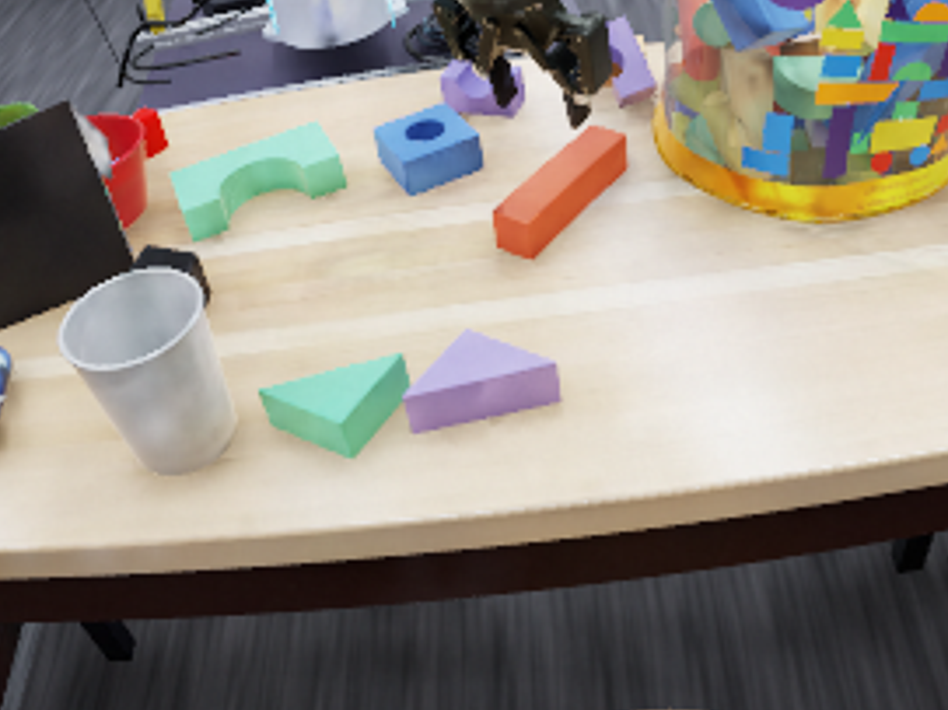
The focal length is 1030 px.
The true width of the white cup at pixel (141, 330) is 3 inches.
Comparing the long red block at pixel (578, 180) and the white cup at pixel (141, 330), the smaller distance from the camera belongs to the white cup.
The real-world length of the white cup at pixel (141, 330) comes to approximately 6 inches.
